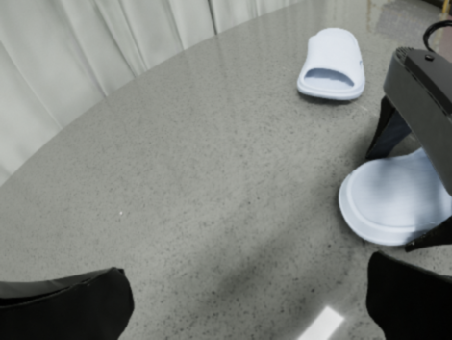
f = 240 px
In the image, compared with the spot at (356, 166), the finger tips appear lower.
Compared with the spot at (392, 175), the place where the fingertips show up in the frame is lower.
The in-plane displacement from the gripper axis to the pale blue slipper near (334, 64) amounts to 0.120 m to the right and 0.183 m up.
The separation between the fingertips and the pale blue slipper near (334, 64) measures 0.311 m.
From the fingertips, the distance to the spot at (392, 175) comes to 0.191 m.
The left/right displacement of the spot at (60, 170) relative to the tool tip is 0.299 m to the left.
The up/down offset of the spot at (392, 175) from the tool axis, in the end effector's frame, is 0.033 m up.
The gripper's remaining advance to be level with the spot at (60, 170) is 0.225 m.
